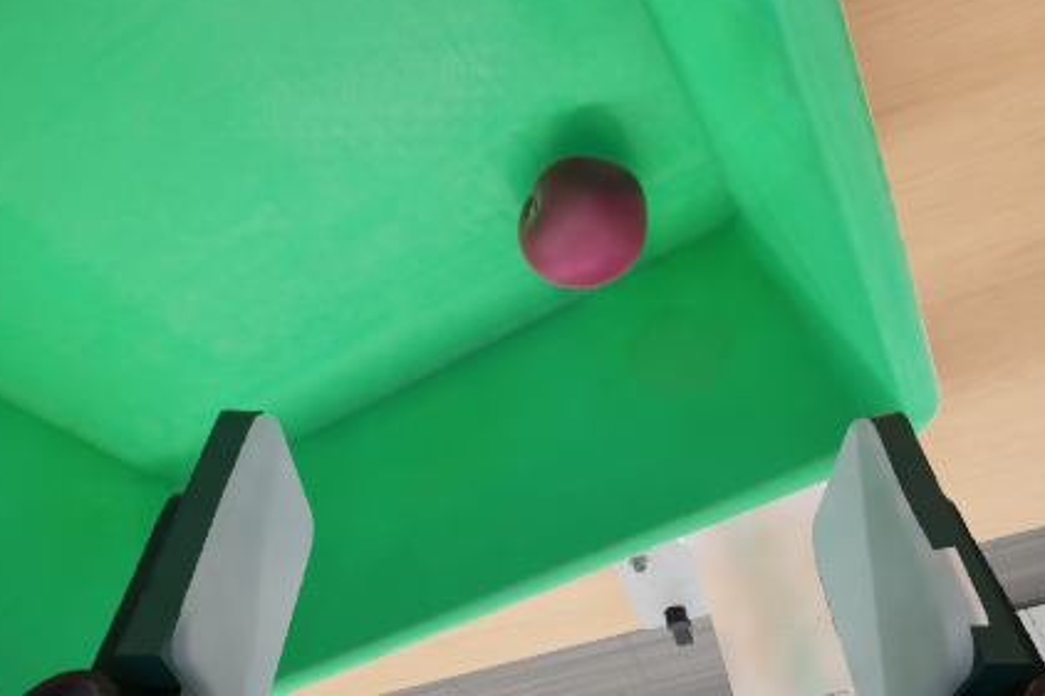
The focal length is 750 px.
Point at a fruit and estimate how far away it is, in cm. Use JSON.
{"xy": [565, 236], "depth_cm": 28.5}
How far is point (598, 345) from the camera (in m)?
0.350
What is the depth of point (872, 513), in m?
0.107
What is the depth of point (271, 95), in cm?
28.0
